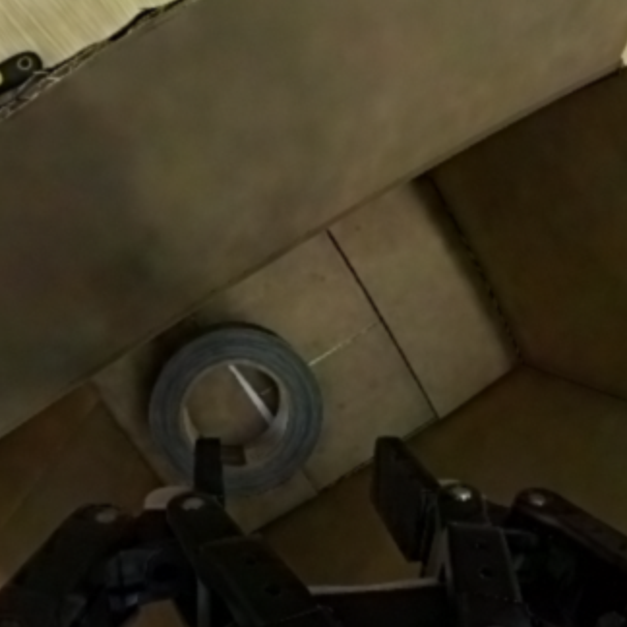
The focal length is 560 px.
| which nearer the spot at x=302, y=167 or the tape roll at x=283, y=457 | The spot at x=302, y=167. |
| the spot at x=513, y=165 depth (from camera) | 0.334 meters. |
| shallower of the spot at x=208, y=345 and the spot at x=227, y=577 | The spot at x=227, y=577. |
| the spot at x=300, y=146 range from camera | 0.138 meters. |
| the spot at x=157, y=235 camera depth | 0.133 meters. |
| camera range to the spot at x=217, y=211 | 0.140 meters. |
